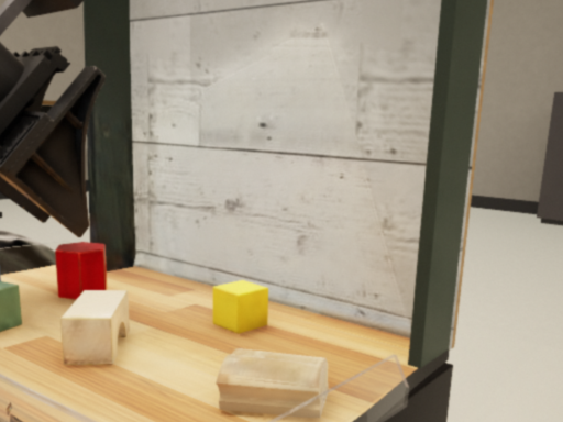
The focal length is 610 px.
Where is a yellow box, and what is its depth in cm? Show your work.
Position in the image: (243, 299)
Edges: (213, 307), (268, 307)
Size in pixels = 268 - 213 = 55 px
Real size ≈ 4.0 cm
Distance from the camera = focal length × real size / size in pixels = 610 × 4.0 / 55 = 44.4 cm
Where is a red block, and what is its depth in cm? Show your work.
Position in the image: (74, 269)
Edges: (56, 272), (106, 269)
Size in pixels = √((106 - 56)² + (272 - 269)²) = 50 px
Real size ≈ 3.9 cm
Distance from the camera = focal length × real size / size in pixels = 610 × 3.9 / 50 = 47.6 cm
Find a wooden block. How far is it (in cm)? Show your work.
Position in the image: (258, 370)
Edges: (269, 414), (275, 352)
Size in pixels = √((275 - 269)² + (414 - 352)²) = 62 px
Real size ≈ 3.3 cm
Distance from the camera = focal length × real size / size in pixels = 610 × 3.3 / 62 = 32.5 cm
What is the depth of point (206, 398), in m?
0.330
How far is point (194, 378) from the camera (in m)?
0.354
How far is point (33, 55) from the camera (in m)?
0.439
